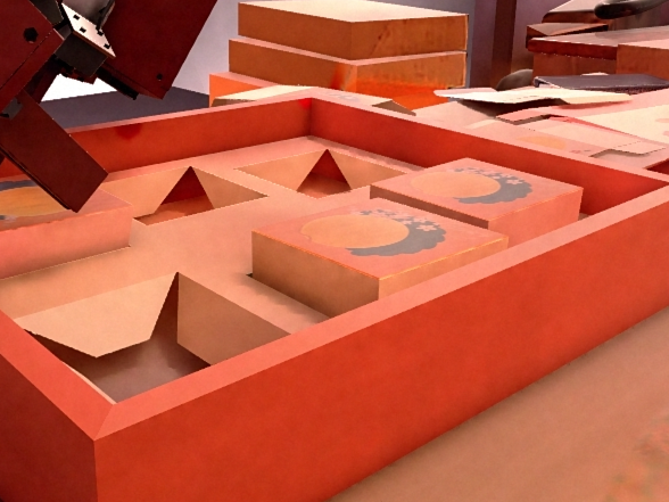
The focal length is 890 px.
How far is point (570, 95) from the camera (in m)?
0.924
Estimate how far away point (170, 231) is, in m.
0.471
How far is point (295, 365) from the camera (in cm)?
28.1
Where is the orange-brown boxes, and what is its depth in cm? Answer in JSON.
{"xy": [315, 29], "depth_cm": 177.7}
